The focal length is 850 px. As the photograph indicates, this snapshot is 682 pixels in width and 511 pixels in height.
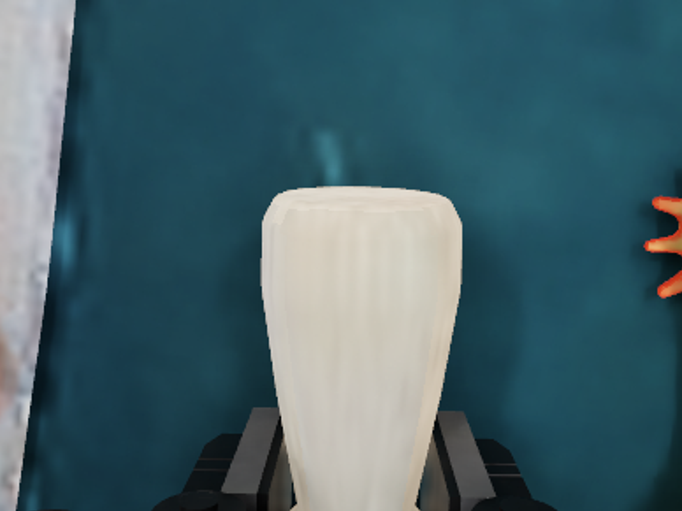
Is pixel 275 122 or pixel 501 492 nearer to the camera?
pixel 501 492

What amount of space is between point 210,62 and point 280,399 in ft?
0.204

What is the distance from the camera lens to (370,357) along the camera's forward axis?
0.396 feet

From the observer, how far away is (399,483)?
130mm

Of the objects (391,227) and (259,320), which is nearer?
(391,227)

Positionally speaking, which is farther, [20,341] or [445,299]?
[20,341]

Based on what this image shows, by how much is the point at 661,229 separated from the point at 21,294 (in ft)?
0.391

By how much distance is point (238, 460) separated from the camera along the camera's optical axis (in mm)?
128

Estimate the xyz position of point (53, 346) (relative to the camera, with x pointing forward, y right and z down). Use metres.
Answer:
(0.163, -0.054, 0.017)

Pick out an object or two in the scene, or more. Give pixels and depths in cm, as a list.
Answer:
- beige wooden toy (348, 392): 12.2 cm

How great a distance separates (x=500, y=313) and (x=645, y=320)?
0.028 m

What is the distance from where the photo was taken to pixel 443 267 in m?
0.123

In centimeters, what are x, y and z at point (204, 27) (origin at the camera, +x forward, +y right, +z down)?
(15.2, -2.4, -4.1)

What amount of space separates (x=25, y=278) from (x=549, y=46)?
10.4 centimetres

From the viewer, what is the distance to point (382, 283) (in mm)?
118

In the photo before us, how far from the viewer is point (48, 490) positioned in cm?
16.8

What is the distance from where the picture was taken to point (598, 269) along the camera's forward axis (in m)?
0.158

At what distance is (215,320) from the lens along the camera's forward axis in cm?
16.1
